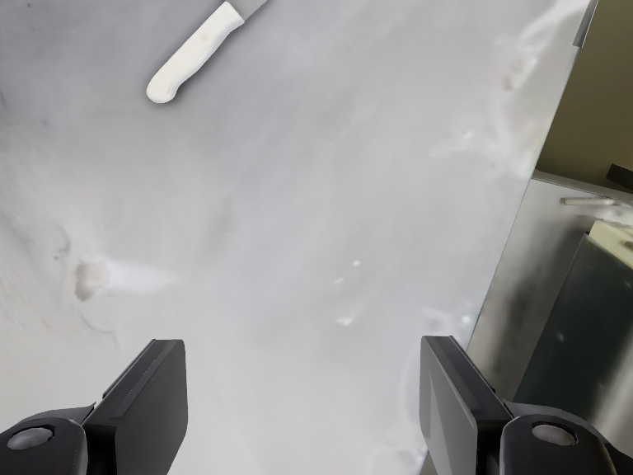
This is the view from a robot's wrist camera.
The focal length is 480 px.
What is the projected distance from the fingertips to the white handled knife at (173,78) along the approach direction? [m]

approx. 0.267 meters

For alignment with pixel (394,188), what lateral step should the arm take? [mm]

67 millimeters right

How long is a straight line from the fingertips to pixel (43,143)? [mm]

approx. 372 millimeters

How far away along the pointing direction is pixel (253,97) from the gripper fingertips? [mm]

approx. 279 millimeters

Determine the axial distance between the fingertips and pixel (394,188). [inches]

approx. 11.4 inches

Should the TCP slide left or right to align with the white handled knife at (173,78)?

left

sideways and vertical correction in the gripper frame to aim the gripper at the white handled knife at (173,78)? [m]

0.104 meters left and 0.111 meters up

